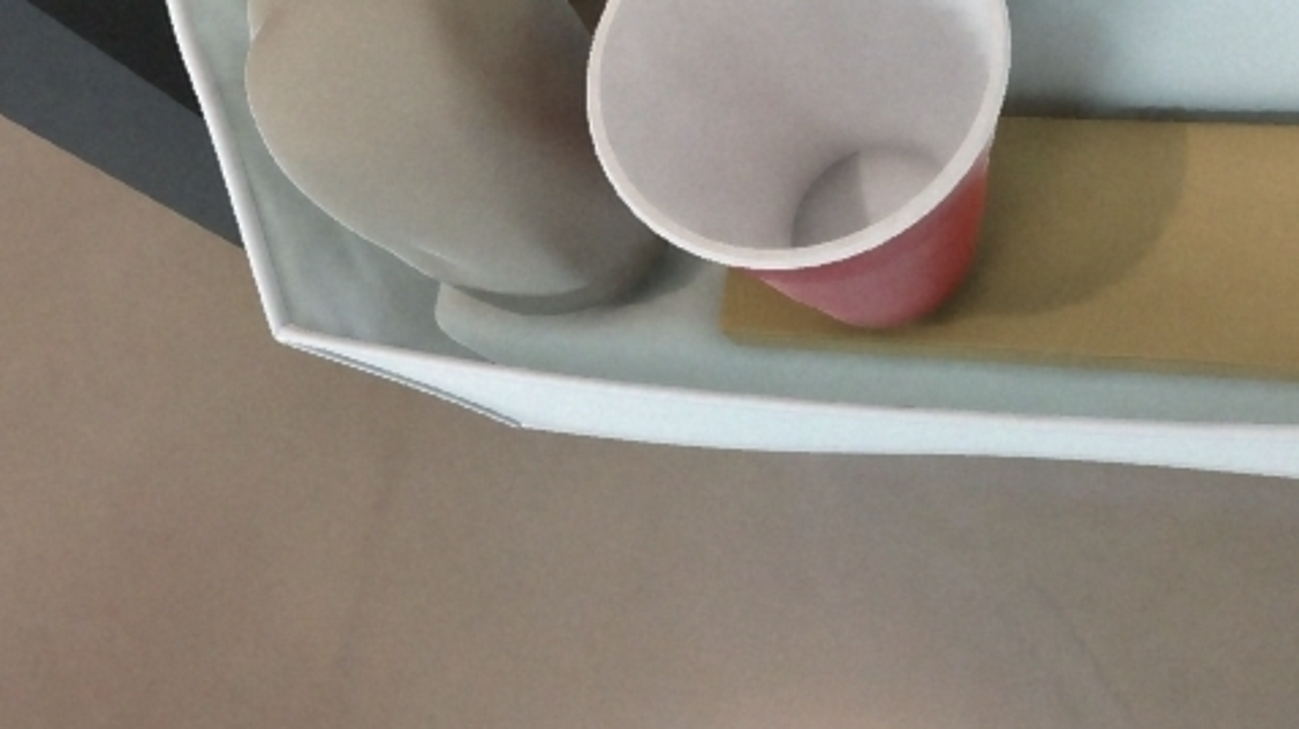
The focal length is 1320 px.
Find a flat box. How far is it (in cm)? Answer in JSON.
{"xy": [1254, 295], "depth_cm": 36.2}
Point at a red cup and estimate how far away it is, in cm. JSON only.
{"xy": [879, 39], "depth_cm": 34.9}
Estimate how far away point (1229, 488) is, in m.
0.820
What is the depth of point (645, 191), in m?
0.290
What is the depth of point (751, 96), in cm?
35.7
